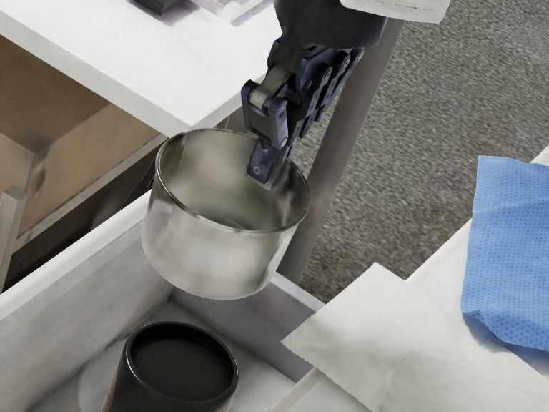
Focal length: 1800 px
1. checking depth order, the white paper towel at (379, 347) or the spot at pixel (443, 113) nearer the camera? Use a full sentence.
Of the white paper towel at (379, 347) and the spot at pixel (443, 113), the shallower in depth is the white paper towel at (379, 347).
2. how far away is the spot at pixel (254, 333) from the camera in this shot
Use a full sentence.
The range from the camera to the spot at pixel (254, 333) is 1.47 metres.
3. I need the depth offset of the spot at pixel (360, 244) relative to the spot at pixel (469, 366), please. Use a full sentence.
The additional distance from the camera to the spot at pixel (360, 244), beyond the spot at pixel (469, 366), is 1.56 metres.
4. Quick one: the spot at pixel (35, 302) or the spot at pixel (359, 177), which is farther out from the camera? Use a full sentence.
Between the spot at pixel (359, 177) and the spot at pixel (35, 302), the object deeper in the scene is the spot at pixel (359, 177).
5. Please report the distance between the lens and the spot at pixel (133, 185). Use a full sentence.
From the viewpoint of this photo, the spot at pixel (133, 185) is 2.16 metres away.
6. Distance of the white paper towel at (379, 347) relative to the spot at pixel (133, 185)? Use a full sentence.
From the spot at pixel (133, 185) to the white paper towel at (379, 347) it is 0.98 metres.
